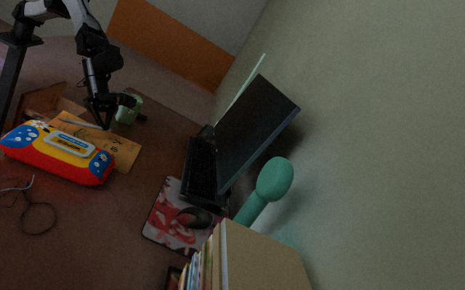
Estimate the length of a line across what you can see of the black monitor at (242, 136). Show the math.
Actual span ≈ 31.7 cm
Endpoints: (216, 169), (280, 90)
Span in pixels = √((280 - 216)² + (169 - 90)²) = 102 px
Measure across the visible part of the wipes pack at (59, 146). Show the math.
Actual span ≈ 10.3 cm
Endpoints: (49, 172), (65, 132)
Span in pixels = √((65 - 49)² + (172 - 132)²) = 43 px
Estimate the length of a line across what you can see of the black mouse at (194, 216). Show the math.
Actual span ≈ 5.6 cm
Endpoints: (192, 228), (196, 207)
Span in pixels = √((196 - 192)² + (228 - 207)²) = 21 px
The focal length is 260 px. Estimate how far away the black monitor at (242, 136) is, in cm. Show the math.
Depth = focal length × actual span / span in pixels = 260 × 31.7 / 102 = 80.8 cm
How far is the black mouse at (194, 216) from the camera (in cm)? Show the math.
Depth = focal length × actual span / span in pixels = 260 × 5.6 / 21 = 69.3 cm
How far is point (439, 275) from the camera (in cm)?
29.7
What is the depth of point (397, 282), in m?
0.333
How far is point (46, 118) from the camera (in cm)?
103.8
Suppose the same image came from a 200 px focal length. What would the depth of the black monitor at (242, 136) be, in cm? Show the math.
Depth = focal length × actual span / span in pixels = 200 × 31.7 / 102 = 62.2 cm
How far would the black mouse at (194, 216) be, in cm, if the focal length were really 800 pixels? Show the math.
Depth = focal length × actual span / span in pixels = 800 × 5.6 / 21 = 213.3 cm
